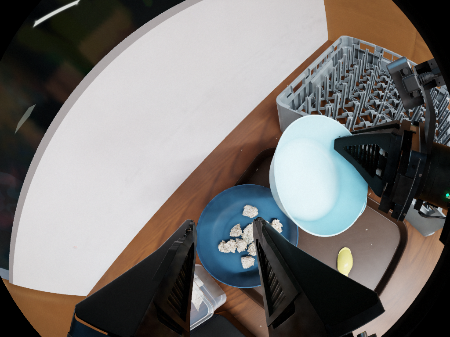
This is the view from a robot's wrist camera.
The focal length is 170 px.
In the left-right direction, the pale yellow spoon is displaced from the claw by 8.7 inches right.
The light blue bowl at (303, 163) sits 5.3 inches from the gripper's fingertips.
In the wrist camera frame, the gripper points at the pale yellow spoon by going down.
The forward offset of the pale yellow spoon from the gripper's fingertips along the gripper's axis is 2.4 inches.
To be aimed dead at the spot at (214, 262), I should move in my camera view down.
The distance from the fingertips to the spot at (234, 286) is 9.4 inches.
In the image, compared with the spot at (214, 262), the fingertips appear higher.
